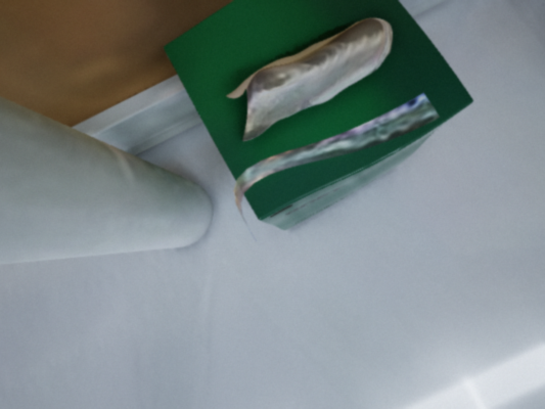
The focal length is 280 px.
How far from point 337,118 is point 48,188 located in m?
0.119

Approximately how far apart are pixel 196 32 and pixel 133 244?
0.120 metres

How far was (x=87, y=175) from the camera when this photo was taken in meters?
0.116

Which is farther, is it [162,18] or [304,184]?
[162,18]

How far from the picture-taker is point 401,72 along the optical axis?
0.437 feet

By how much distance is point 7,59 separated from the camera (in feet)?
0.572

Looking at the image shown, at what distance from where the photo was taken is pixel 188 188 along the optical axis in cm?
21.4

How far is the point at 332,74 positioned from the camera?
4.63 inches

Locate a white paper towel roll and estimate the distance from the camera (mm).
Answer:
(43, 206), 100 mm

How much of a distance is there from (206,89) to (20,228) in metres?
0.095

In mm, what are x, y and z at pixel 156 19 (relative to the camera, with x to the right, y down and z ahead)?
(-75, -121, 189)

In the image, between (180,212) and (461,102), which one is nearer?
(461,102)

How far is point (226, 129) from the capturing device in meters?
0.142

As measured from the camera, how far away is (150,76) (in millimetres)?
232

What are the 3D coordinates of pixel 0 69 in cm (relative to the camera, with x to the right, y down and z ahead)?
(-16.2, -8.1, 17.8)

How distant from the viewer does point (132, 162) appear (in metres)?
0.154

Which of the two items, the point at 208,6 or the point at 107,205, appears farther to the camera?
the point at 208,6

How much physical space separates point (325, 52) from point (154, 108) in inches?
6.55
